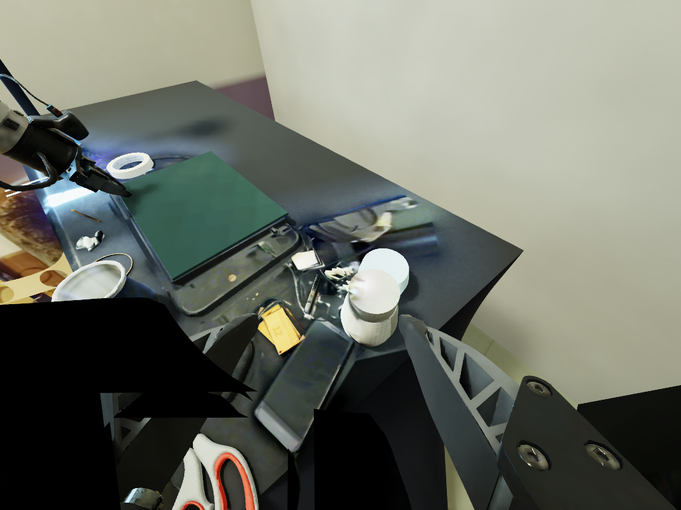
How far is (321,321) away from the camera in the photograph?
1.257 feet

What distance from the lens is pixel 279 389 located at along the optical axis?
0.323 m

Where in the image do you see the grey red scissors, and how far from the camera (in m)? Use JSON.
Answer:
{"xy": [209, 453], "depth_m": 0.280}

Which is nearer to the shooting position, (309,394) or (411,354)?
(411,354)

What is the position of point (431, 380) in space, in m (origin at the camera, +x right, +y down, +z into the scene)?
(0.035, 0.048, 0.093)

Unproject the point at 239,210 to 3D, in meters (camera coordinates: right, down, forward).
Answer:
(-0.216, -0.096, 0.513)

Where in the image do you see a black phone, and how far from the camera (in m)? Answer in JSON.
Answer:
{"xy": [282, 406], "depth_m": 0.311}

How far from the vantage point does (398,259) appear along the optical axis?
15.73 inches

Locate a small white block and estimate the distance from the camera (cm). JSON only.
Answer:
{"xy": [310, 256], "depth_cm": 46.9}

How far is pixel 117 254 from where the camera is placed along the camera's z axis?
48.0 centimetres

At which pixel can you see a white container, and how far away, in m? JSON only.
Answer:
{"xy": [370, 315], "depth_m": 0.291}

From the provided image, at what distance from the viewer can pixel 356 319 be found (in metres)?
0.313

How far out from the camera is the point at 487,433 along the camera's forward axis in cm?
6.2

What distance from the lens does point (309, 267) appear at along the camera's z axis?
455 mm

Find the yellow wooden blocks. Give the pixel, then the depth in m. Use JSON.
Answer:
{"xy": [286, 331], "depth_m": 0.372}

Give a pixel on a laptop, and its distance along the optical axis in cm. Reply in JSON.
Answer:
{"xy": [167, 216], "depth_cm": 50.2}

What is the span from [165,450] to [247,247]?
433mm

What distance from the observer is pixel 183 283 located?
424mm

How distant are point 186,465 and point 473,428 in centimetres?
35.3

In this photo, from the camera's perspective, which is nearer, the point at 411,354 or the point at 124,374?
the point at 124,374

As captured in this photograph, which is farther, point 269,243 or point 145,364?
point 269,243

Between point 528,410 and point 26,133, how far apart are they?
0.677m
